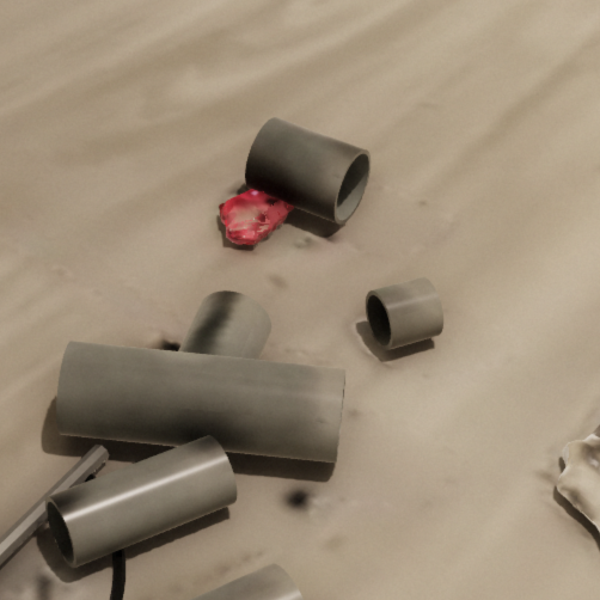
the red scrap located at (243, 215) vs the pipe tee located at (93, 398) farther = the red scrap
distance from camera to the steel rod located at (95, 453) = 591 mm
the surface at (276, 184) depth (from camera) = 693 mm
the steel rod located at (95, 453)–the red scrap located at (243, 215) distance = 141 mm
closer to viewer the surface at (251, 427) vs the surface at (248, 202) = the surface at (251, 427)
